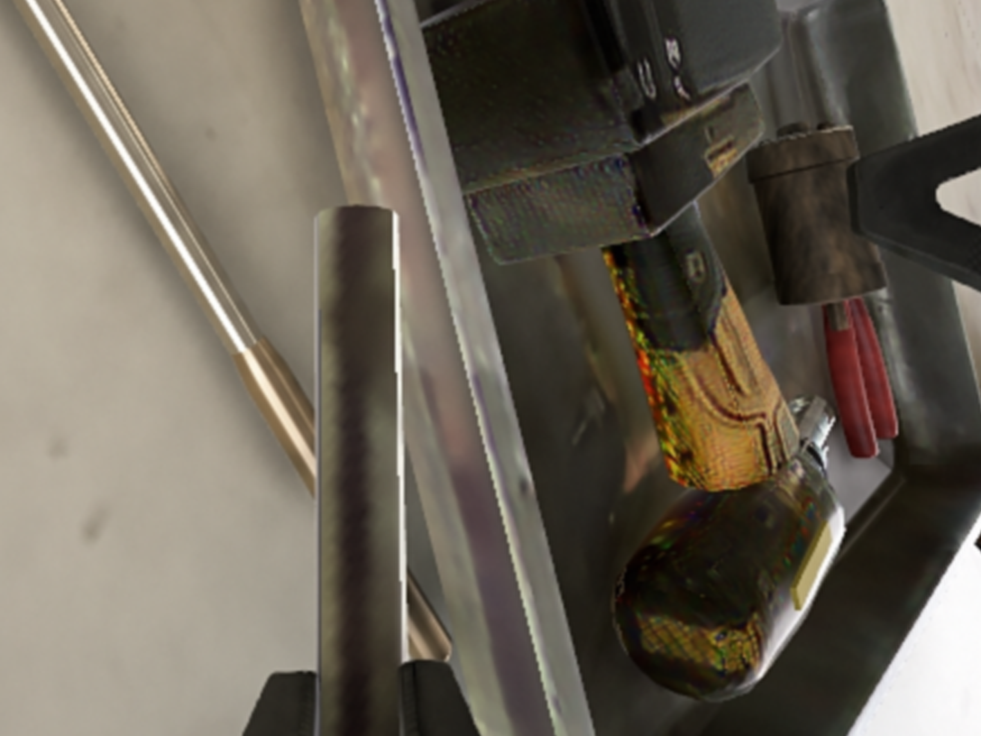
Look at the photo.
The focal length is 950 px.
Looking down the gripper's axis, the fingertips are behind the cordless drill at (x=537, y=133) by 185 millimetres.
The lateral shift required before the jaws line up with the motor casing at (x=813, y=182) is 225 millimetres to the right.
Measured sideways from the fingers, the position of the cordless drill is 51 millimetres to the right.
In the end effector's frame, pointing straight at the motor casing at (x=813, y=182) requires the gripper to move down.
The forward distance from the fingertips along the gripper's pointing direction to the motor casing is 360 millimetres.
